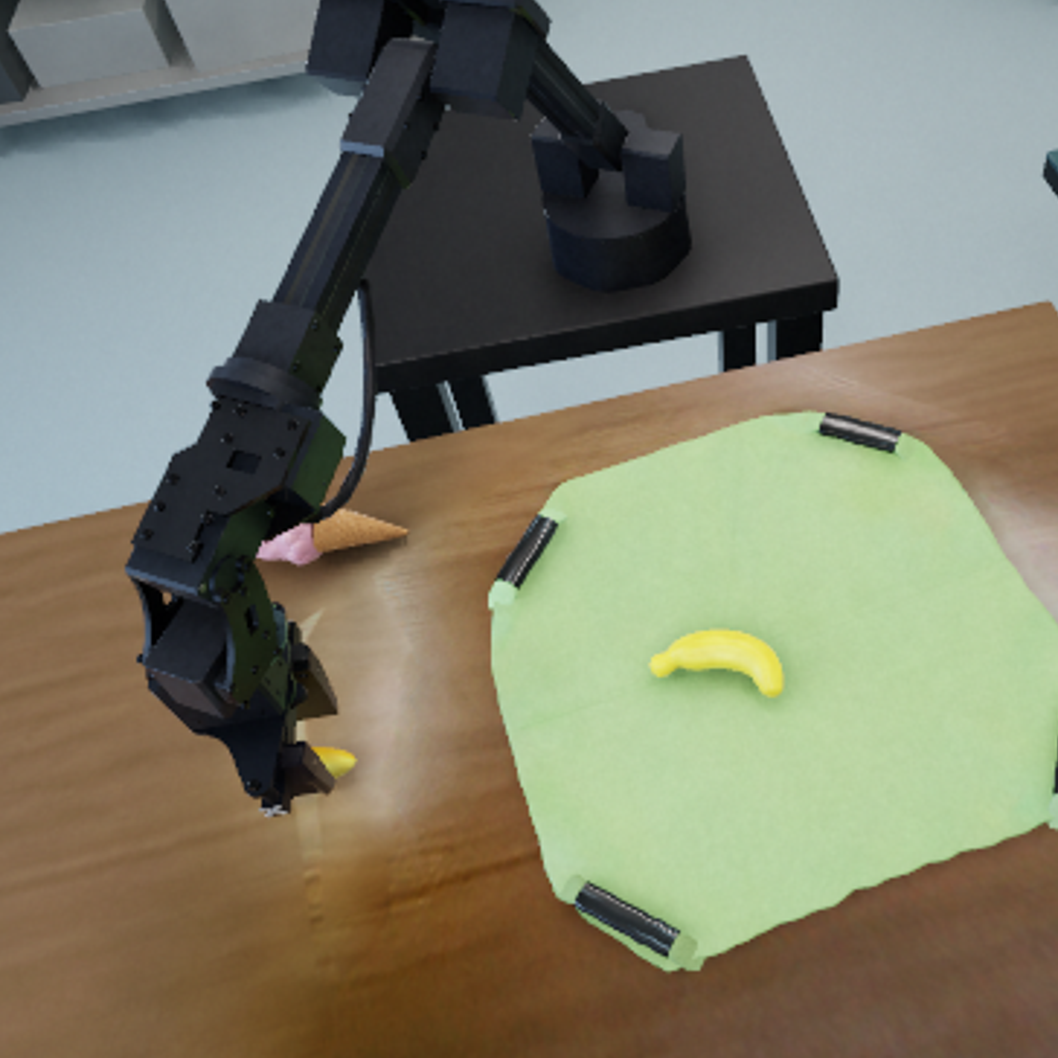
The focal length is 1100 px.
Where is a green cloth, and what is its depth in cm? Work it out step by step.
Position in the image: (873, 597)
Edges: (517, 768), (1022, 580)
Size in pixels = √((1022 - 517)² + (768 - 580)²) = 539 px
True size ≈ 30.1 cm
Depth = focal length × true size / size in pixels = 1100 × 30.1 / 539 = 61.4 cm
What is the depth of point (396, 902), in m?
0.550
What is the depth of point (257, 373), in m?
0.441
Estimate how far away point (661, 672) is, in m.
0.600
